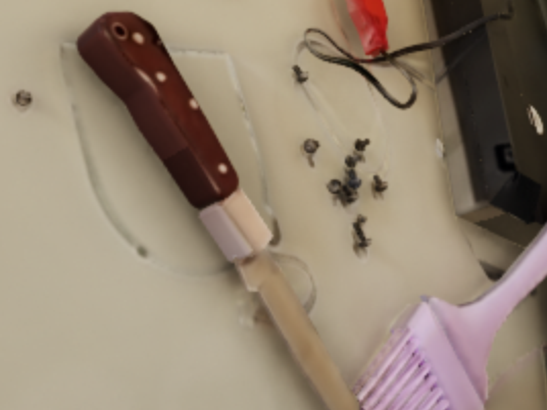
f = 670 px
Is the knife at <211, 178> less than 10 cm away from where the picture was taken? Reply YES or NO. NO
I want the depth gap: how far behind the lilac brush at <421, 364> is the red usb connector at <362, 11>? Around 4.7 cm
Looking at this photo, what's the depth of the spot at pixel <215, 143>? Around 21.0 cm
